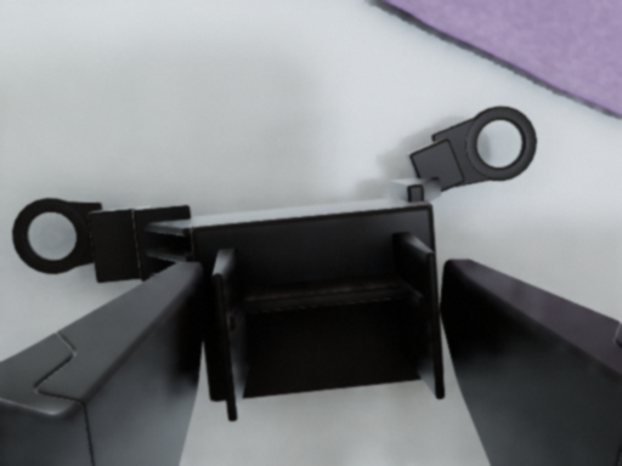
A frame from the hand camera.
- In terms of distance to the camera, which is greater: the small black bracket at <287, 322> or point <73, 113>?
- Looks like point <73, 113>.
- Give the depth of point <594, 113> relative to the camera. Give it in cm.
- 16.5 centimetres from the camera.
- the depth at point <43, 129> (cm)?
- Looks like 16.5 centimetres.
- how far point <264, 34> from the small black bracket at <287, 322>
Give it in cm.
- The distance is about 8.8 centimetres.
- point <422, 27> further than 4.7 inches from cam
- Yes
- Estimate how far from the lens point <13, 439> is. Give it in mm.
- It's roughly 46 millimetres from the lens.
